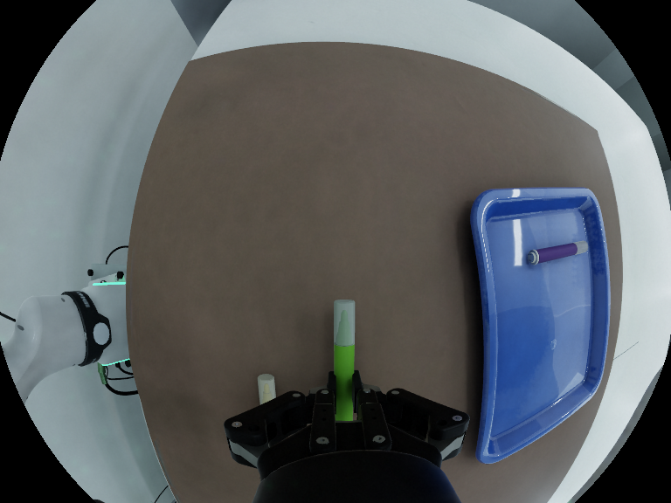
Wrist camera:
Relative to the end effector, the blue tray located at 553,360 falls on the right.
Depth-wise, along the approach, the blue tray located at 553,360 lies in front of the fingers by 1.6 cm.
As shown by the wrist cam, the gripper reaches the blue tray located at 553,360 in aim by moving down.
